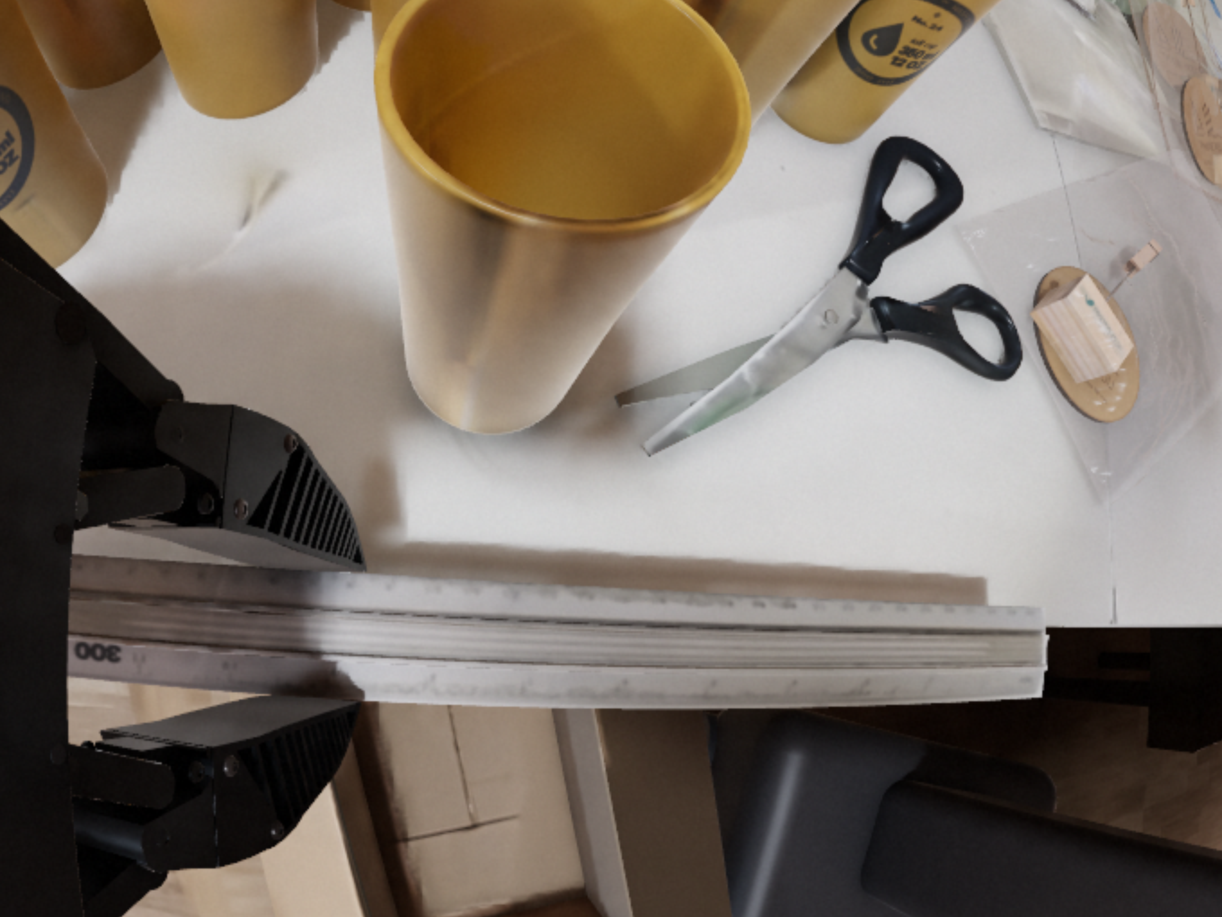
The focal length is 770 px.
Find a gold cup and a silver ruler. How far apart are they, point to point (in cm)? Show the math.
Gold cup: pixel (565, 74), depth ≈ 14.5 cm
Silver ruler: pixel (182, 617), depth ≈ 16.8 cm
Offset across the image ≈ 15.5 cm
Depth offset = 16.8 - 14.5 = 2.3 cm
Straight-line distance = √(offset across the image² + depth offset²) = √(15.5² + 2.3²) = 15.7 cm
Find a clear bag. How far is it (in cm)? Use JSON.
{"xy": [1138, 319], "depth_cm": 29.0}
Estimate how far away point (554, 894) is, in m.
0.922
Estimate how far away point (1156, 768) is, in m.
1.271
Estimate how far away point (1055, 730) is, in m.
1.187
